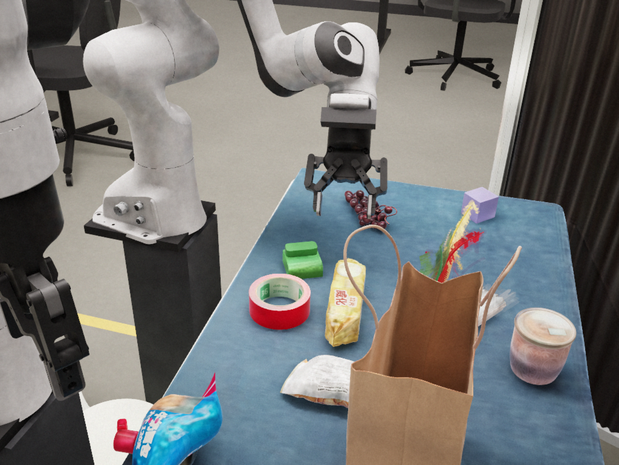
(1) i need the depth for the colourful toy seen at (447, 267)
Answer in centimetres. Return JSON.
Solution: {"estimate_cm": 100.4}
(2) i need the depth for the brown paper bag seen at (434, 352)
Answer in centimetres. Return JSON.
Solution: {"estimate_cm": 81.1}
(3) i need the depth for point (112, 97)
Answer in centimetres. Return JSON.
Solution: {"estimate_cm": 109.2}
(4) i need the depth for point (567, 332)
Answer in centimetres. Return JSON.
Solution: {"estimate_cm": 93.8}
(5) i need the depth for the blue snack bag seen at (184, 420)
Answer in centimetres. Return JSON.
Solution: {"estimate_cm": 77.2}
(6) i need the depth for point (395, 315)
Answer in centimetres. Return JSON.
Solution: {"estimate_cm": 76.1}
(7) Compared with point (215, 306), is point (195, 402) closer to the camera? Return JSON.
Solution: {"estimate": true}
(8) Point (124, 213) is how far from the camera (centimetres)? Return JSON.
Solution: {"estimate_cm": 125.1}
